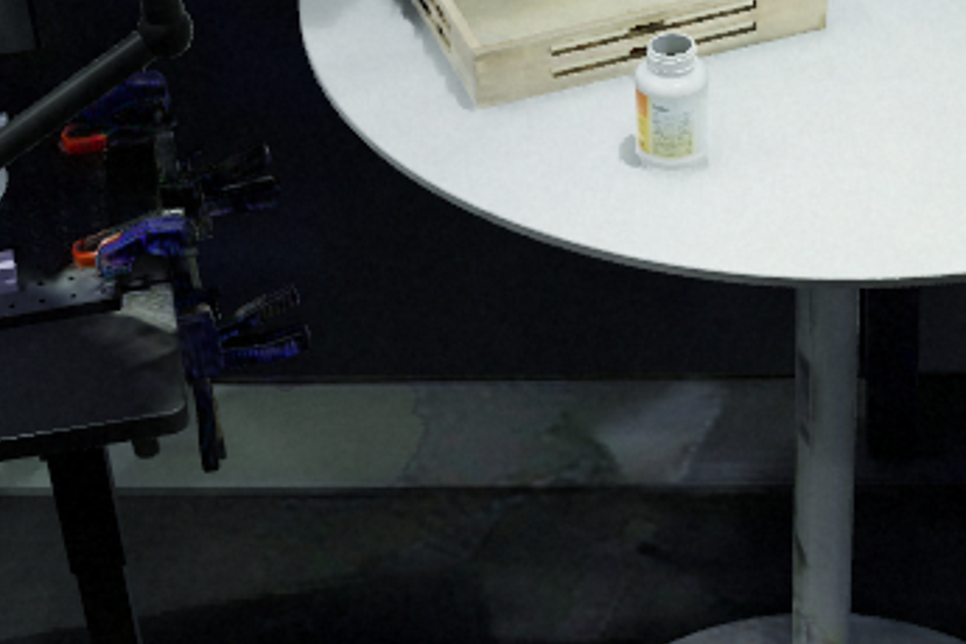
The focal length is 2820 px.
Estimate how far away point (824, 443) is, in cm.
271.1
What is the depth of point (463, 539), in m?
3.502
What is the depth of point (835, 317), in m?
2.615
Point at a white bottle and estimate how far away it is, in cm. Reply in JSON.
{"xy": [673, 149], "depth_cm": 216.6}
